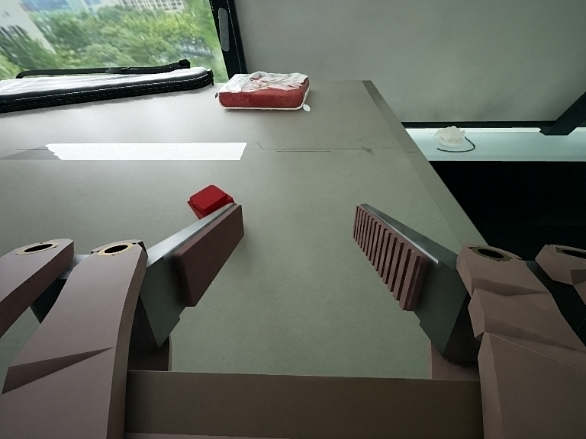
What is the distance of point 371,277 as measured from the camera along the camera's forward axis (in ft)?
0.53

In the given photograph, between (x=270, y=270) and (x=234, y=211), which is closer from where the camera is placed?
(x=234, y=211)

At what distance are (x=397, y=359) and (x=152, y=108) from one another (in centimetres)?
64.5

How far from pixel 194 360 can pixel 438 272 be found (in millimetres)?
162

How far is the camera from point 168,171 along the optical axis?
0.28 m

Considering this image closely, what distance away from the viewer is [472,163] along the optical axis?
83.6 cm

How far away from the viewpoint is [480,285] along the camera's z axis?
3.1cm

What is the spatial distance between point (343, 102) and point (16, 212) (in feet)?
1.90

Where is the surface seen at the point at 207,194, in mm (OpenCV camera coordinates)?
(-83, -24, 174)

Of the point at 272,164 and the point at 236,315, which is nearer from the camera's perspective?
the point at 236,315

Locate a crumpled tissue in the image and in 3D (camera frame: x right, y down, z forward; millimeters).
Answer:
[452,134], at (714, -380, 806)

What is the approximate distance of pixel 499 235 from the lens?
43.09 inches

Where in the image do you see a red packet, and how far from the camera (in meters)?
(234,90), 0.405 meters

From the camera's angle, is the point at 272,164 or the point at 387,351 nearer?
the point at 387,351

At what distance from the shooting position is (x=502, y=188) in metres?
0.94

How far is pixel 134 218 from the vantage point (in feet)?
0.71

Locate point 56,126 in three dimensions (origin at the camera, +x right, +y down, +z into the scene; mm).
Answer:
(-519, -203, 395)

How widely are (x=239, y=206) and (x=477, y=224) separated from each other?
159.5 centimetres

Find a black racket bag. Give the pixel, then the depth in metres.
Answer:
[69,93], 0.460 metres

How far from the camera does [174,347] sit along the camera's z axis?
135mm
